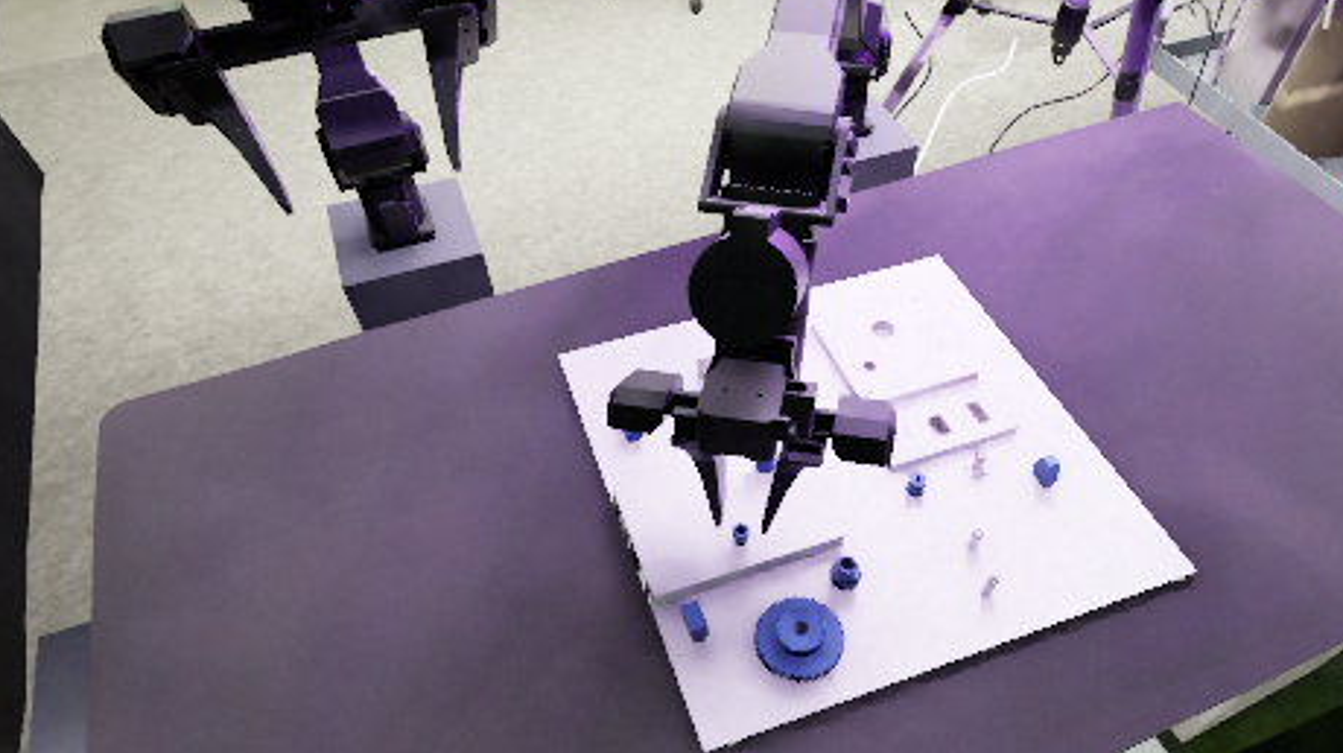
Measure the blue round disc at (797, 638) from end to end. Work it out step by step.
Actual size ≈ 6.1 cm
Opposite edges: (768, 608), (830, 671)
Size in the image = √((830 − 768)² + (671 − 608)²) = 88 px
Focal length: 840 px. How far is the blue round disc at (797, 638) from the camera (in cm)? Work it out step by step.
Distance = focal length × actual size / size in the image = 840 × 6.1 / 88 = 58.2 cm
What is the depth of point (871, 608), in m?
0.599
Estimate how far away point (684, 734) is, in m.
0.553
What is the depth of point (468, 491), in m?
0.671
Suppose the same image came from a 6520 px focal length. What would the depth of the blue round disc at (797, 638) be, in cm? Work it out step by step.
Distance = focal length × actual size / size in the image = 6520 × 6.1 / 88 = 452.0 cm
